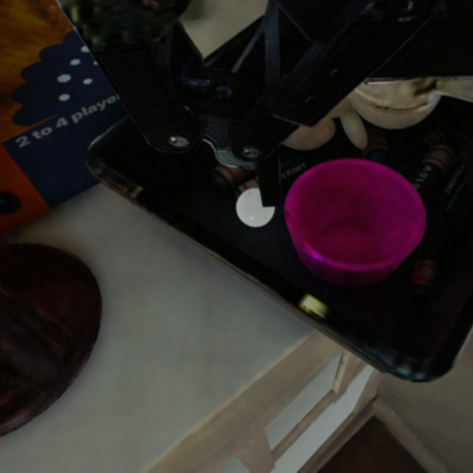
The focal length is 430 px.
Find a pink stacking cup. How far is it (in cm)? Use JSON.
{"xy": [368, 217], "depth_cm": 21.4}
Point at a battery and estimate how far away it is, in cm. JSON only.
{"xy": [433, 161], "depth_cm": 22.5}
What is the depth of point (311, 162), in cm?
24.5
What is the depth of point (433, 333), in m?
0.15
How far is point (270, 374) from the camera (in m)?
0.19
